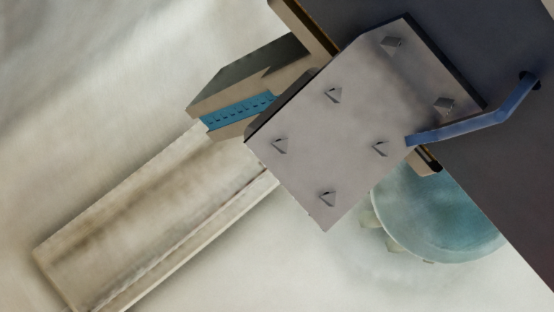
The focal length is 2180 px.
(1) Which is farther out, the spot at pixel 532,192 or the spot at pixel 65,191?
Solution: spot at pixel 65,191
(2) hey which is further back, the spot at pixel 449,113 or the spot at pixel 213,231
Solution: spot at pixel 213,231
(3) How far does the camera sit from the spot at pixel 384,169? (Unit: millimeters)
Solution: 478
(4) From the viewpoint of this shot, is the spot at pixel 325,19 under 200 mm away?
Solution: No.
